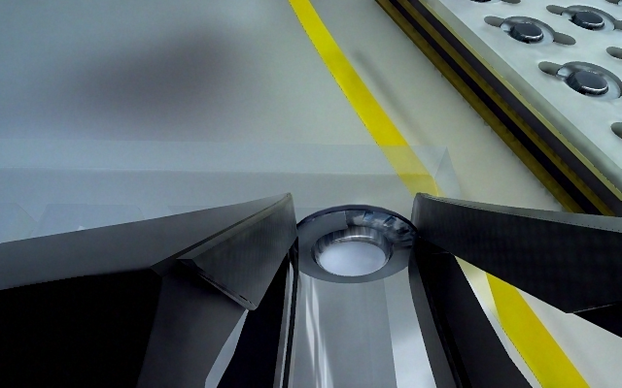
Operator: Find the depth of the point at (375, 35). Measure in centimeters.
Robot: ~24.1cm.
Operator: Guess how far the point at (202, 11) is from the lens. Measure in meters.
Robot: ~0.255m.
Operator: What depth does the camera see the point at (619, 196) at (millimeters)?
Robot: ~137mm.
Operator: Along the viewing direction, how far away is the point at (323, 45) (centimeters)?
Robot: ~23.3cm.
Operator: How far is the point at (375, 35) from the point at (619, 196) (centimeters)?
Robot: ~18.2cm.
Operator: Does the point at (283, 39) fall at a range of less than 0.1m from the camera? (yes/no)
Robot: No.
